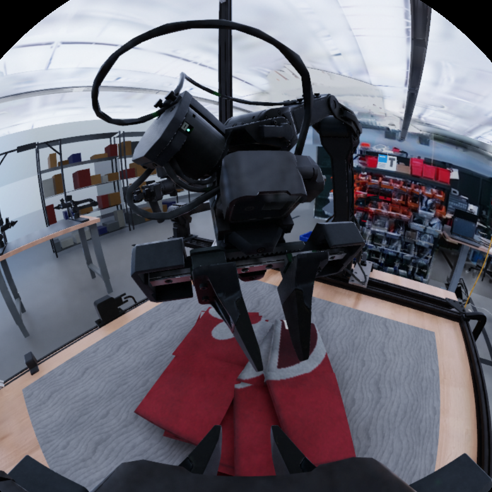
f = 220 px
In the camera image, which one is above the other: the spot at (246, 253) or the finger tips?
The spot at (246, 253).
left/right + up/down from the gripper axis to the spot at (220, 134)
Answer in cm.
Left 2.2 cm, up 21.3 cm.
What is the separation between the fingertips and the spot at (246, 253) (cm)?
Around 12.1 cm.
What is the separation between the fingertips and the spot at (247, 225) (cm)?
Around 14.1 cm.
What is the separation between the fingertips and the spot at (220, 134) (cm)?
Around 22.8 cm.
